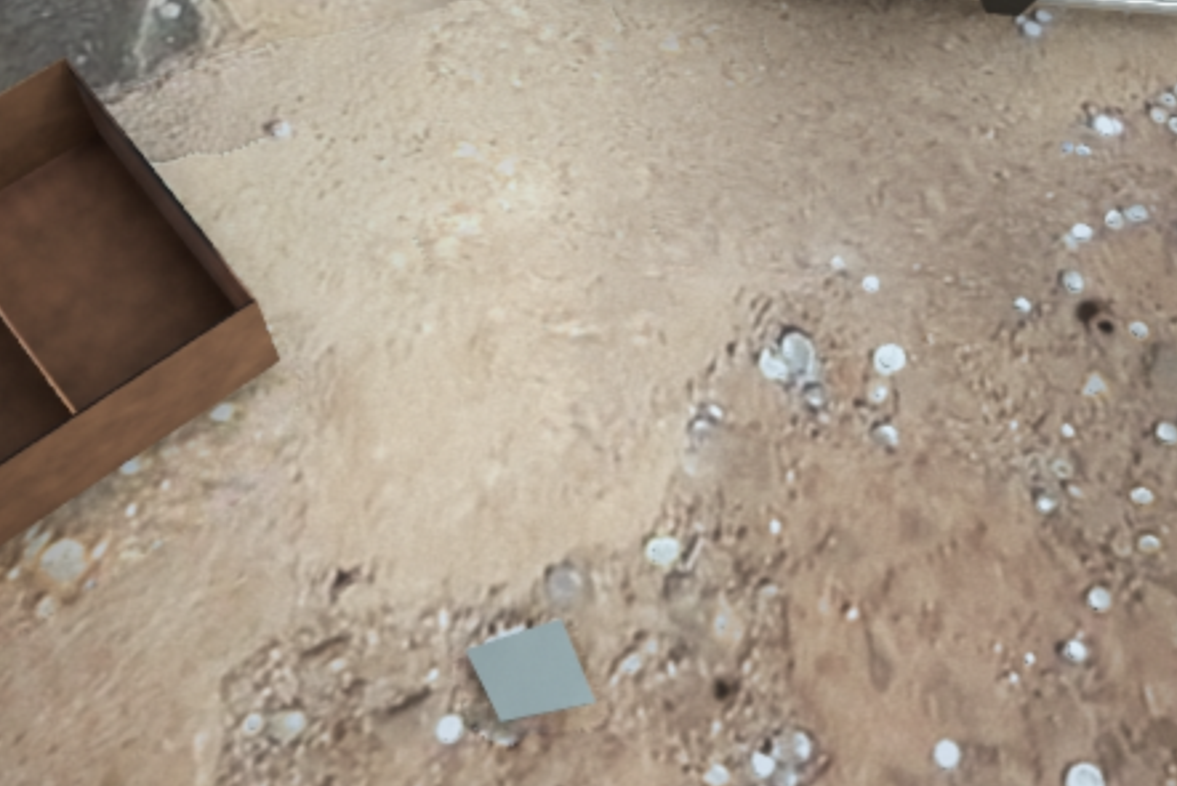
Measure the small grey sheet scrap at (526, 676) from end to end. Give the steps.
Physical size ≈ 3.1 cm
Edge pixels: (484, 691), (577, 660)
Size in pixels = sqrt((577 - 484)^2 + (691 - 660)^2) = 98 px
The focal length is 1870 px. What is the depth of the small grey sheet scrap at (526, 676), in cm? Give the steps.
Depth = focal length * physical size / size in pixels = 1870 * 3.1 / 98 = 59.2 cm
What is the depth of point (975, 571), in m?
0.632
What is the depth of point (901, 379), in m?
0.673
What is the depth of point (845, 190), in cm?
71.4
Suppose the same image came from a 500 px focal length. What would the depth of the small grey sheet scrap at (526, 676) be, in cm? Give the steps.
Depth = focal length * physical size / size in pixels = 500 * 3.1 / 98 = 15.8 cm
